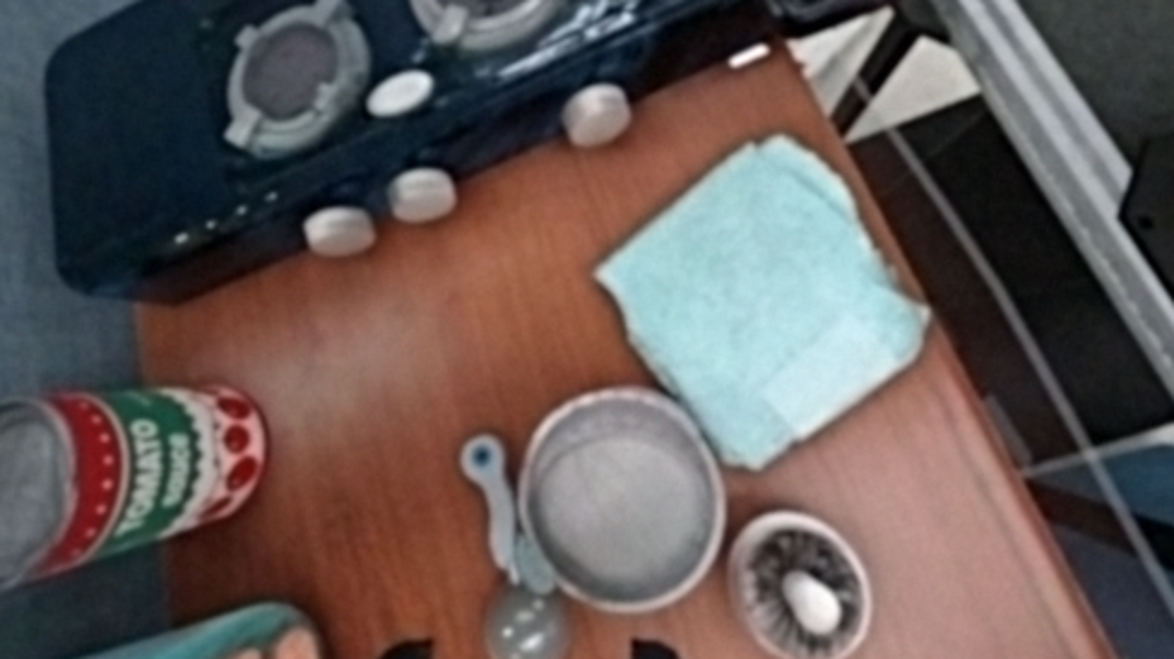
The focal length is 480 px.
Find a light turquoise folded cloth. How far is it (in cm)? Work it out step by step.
Position in the image: (759, 304)
Endpoints: (685, 195), (846, 408)
Size in pixels = √((846 − 685)² + (408 − 195)²) = 267 px
Real size ≈ 10.7 cm
Depth = focal length × real size / size in pixels = 480 × 10.7 / 267 = 19.2 cm
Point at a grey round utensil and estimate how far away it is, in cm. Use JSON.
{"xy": [525, 616], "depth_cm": 18.6}
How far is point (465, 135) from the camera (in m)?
0.209
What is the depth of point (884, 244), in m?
0.201
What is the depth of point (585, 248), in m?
0.226
